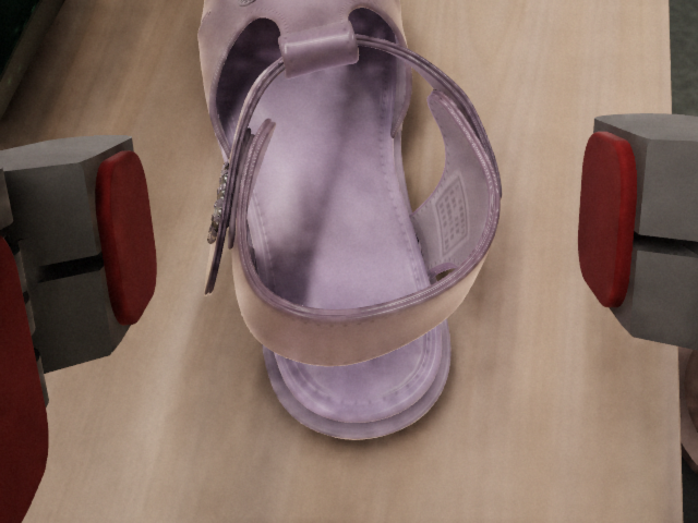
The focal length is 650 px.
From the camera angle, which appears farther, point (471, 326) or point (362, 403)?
point (471, 326)

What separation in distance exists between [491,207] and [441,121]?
0.099 ft

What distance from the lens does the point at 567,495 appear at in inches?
6.91

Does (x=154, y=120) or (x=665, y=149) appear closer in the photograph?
(x=665, y=149)

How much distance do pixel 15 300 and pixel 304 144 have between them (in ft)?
0.467

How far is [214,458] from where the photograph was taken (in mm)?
181

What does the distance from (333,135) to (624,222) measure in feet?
0.387

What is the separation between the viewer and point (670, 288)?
10.7cm

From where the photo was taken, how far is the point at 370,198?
20.0 centimetres

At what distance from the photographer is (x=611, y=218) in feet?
0.379

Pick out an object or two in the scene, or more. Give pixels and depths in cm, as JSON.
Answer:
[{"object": "purple sandal", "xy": [324, 102], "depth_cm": 21.6}]

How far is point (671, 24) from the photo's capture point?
1080 mm

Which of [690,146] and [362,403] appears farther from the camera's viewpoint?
[362,403]

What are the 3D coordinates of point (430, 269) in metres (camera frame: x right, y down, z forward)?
(0.024, 0.002, 0.190)

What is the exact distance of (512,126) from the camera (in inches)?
8.96

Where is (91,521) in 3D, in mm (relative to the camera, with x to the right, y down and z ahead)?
(-69, 70, 175)

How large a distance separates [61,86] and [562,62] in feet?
0.602

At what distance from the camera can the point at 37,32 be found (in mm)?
244
